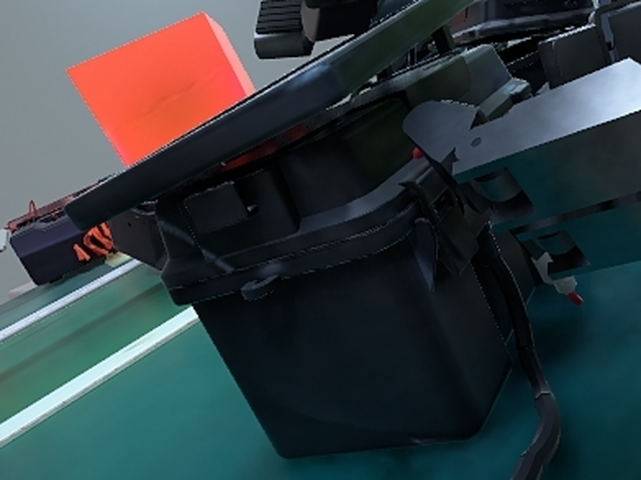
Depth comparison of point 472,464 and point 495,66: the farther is point 495,66.
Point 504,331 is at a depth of 27.2 centimeters.
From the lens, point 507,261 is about 29.0 centimeters away.
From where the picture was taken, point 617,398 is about 20.9 centimeters away.
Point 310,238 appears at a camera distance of 21.3 centimeters.
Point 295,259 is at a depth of 21.9 centimeters.
